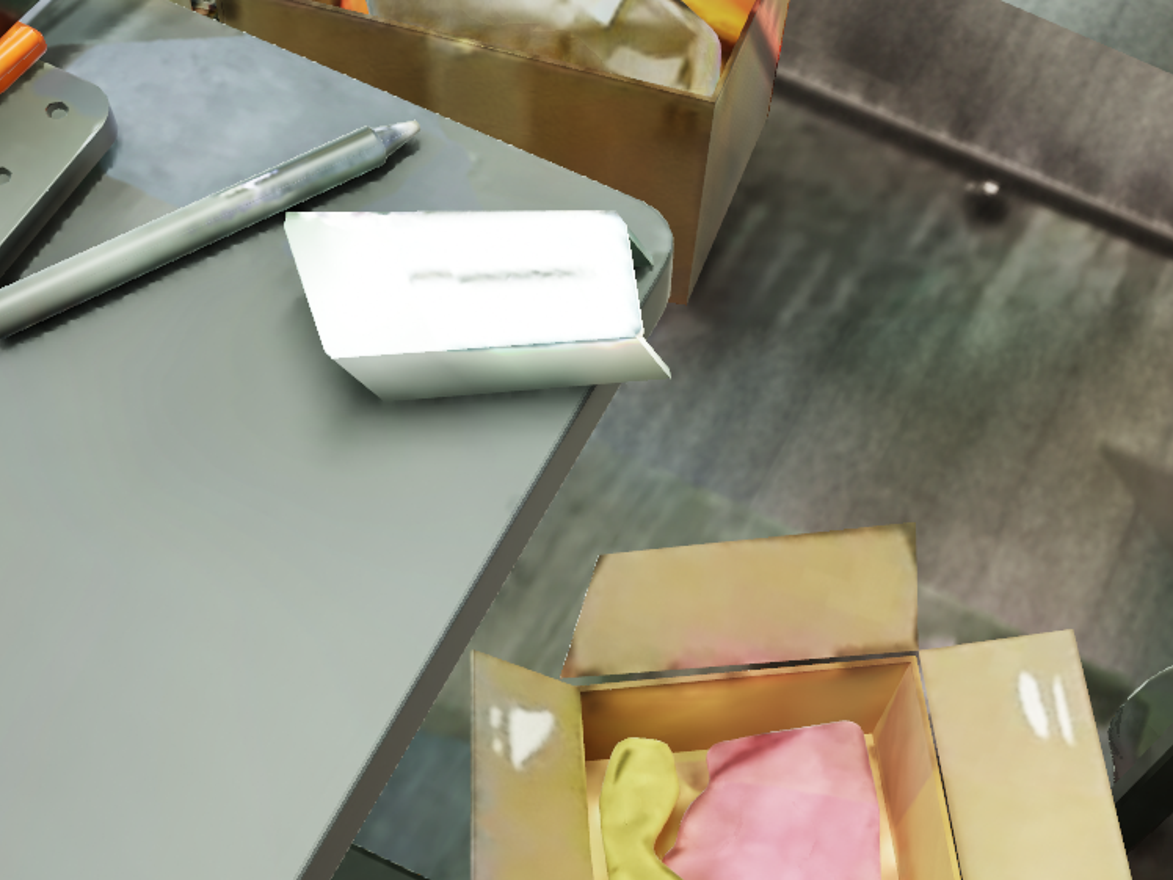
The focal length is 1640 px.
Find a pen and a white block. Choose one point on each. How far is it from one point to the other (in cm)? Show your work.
Pen: pixel (83, 269), depth ≈ 41.2 cm
White block: pixel (508, 312), depth ≈ 40.2 cm
Gap across the image ≈ 10.9 cm
Depth gap = 41.2 - 40.2 = 1.0 cm
Straight-line distance = √(gap across the image² + depth gap²) = √(10.9² + 1.0²) = 10.9 cm
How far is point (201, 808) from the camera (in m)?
0.366
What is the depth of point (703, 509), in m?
1.239
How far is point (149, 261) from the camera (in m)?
0.420
